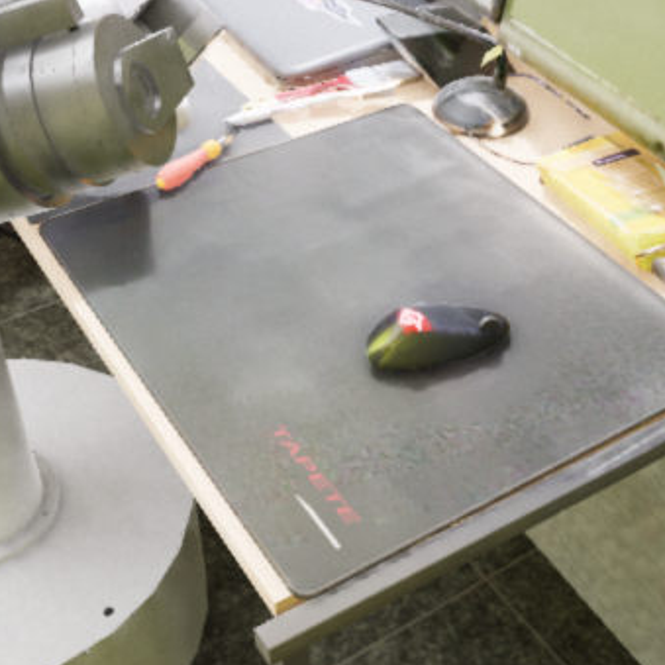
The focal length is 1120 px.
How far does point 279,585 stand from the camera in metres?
0.719

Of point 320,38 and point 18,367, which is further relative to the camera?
point 18,367

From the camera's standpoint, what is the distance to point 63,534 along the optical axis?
1.309 meters

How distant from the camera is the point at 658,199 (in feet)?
3.205

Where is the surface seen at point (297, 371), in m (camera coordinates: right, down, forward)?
(-0.027, 0.030, 0.861)

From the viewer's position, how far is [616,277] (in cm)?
94.4

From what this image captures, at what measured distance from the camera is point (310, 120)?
1133mm

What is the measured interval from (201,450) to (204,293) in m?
0.173

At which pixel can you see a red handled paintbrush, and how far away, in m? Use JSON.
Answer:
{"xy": [387, 71], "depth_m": 1.180}

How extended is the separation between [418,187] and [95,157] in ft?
1.966

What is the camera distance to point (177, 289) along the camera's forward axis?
935 mm

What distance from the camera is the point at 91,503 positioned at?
1344 millimetres

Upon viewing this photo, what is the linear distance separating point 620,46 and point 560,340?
258 millimetres

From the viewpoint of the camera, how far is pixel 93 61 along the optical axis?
45.6 centimetres

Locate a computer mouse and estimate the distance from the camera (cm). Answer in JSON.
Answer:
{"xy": [473, 332], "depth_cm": 86.4}

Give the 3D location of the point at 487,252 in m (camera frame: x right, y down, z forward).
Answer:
(0.135, -0.070, 0.970)

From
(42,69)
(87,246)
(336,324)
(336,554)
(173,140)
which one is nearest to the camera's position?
(42,69)

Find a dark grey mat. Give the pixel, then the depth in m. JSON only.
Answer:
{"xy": [332, 436], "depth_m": 0.811}

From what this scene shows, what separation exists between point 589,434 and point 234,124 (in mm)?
501

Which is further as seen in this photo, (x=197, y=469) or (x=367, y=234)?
(x=367, y=234)
